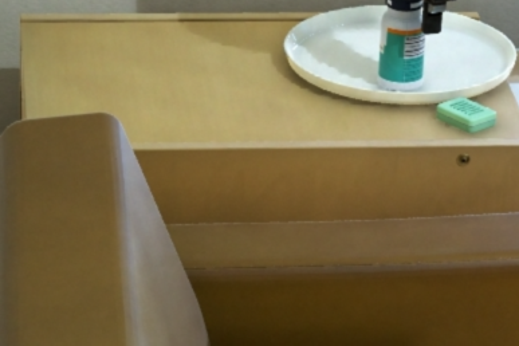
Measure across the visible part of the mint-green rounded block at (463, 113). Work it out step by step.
Actual size ≈ 6.2 cm
Endpoints: (439, 103), (492, 126)
Apparent size = √((492 - 439)² + (126 - 103)²) = 58 px
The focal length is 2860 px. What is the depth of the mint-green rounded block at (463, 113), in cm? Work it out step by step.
Depth = focal length · actual size / apparent size = 2860 · 6.2 / 58 = 305.7 cm
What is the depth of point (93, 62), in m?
3.22
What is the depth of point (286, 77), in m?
3.21
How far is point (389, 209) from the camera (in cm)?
306.4
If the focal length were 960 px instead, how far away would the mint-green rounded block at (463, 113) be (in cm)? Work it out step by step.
Depth = focal length · actual size / apparent size = 960 · 6.2 / 58 = 102.6 cm
